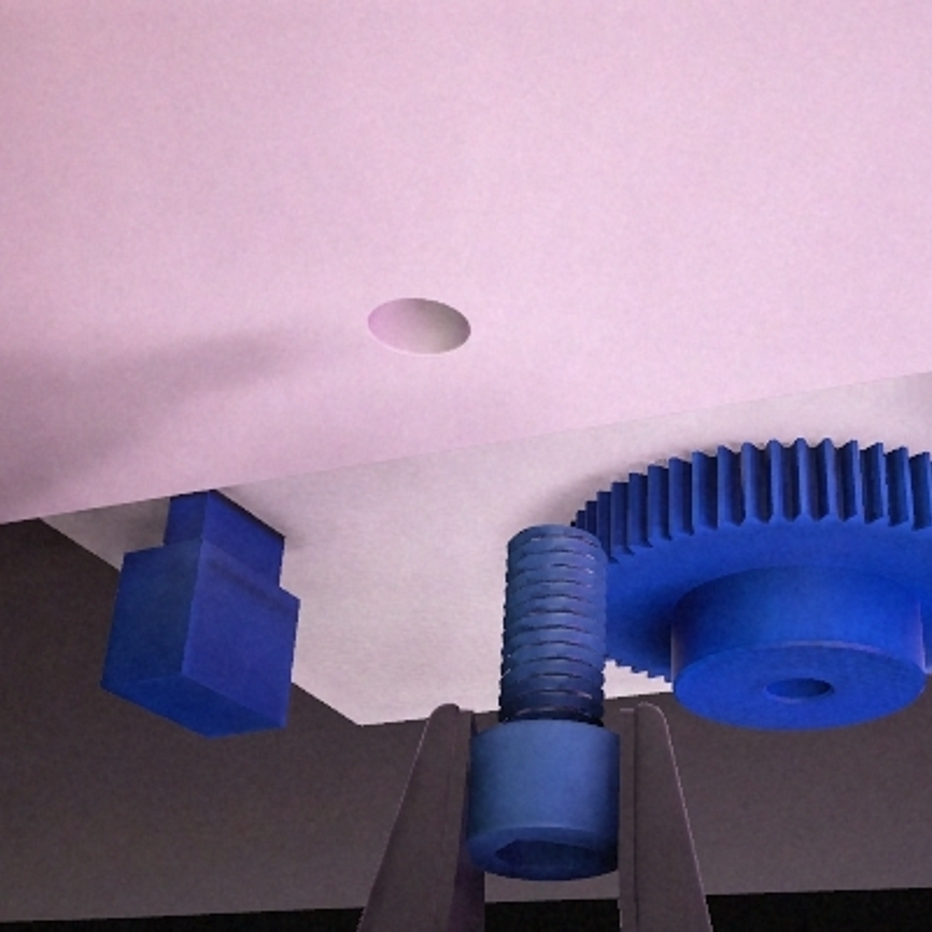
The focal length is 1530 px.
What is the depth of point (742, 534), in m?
0.183
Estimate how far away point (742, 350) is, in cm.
14.0
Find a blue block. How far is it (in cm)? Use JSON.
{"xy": [215, 641], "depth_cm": 18.5}
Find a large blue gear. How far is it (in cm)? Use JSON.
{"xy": [816, 583], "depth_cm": 18.9}
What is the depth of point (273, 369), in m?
0.143
